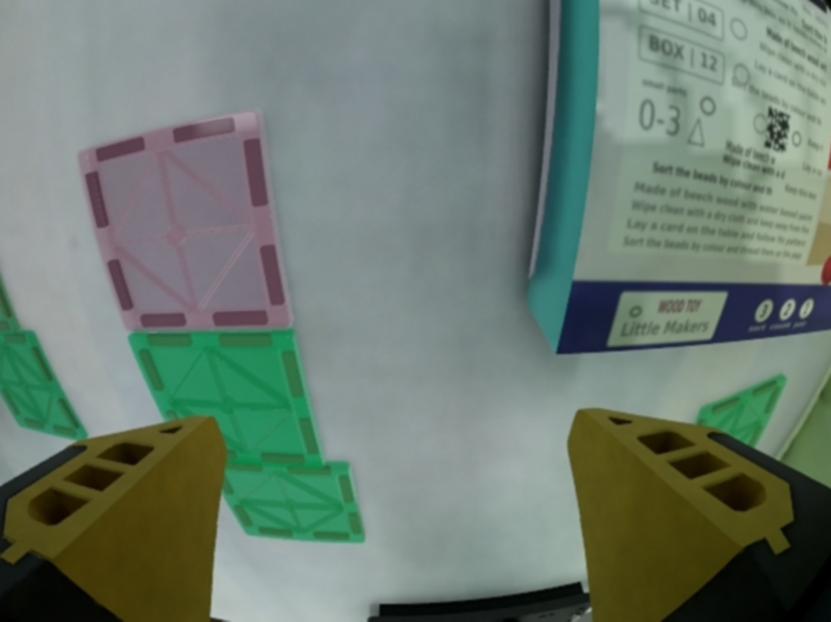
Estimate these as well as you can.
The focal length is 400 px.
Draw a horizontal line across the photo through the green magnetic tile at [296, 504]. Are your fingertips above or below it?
above
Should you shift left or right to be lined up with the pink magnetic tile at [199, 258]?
left
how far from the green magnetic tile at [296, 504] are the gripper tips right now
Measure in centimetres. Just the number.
13.0
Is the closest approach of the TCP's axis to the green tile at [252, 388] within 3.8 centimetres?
no
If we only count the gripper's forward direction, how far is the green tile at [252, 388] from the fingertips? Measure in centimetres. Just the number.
4.8
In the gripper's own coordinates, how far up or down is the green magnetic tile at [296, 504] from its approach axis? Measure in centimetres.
down: 10.9
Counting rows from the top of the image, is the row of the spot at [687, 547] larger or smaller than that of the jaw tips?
larger
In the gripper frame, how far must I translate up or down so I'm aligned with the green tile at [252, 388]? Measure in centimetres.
down: 2.7
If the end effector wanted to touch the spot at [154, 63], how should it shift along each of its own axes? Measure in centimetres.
left: 7.8, up: 9.5, forward: 5.4
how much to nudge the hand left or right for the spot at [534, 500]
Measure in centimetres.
right: 7.7
